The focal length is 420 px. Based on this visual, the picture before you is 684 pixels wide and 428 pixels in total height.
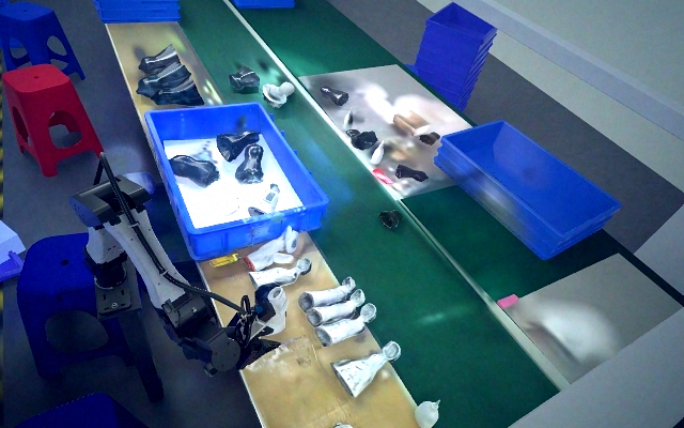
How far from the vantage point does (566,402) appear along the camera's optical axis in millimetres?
263

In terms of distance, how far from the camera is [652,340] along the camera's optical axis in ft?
1.017

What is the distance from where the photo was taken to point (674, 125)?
0.562 metres

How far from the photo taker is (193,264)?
6.068 feet

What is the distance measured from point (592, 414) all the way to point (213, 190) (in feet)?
4.054

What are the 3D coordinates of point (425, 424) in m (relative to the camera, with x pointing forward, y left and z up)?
(0.923, -0.186, -0.465)

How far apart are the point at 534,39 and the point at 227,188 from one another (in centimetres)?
98.2

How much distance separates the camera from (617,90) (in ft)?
2.013

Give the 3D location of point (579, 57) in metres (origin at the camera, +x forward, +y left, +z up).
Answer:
(0.648, -0.370, 0.243)

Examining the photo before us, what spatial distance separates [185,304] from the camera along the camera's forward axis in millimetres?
760

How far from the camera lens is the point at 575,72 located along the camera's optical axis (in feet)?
2.164

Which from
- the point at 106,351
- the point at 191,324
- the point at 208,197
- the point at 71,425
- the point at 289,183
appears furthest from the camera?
the point at 106,351

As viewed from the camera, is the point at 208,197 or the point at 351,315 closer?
the point at 351,315

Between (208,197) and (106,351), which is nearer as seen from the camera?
(208,197)

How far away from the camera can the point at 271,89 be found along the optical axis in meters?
1.760

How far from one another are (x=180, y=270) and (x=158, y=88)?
766 millimetres

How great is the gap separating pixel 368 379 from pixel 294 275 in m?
0.336
